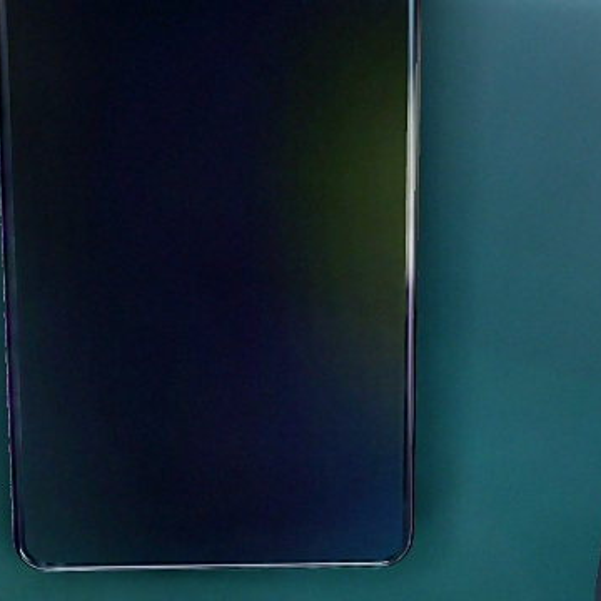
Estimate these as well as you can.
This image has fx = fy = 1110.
teleop check: sideways distance from claw to the black phone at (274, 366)? Reply in plain English. -> The arm's lateral step to align the jaws with the black phone is 1.1 cm to the right.
How close are the fingertips to the point at (308, 373), distance-wise? Reply in plain English. -> The distance separating the point at (308, 373) from the fingertips is 6.4 cm.
fingertips to the black phone, forward component along the gripper's pointing direction only? Reply in plain English. -> Measured along the approach axis, the fingertips are short of the black phone by 6.2 cm.
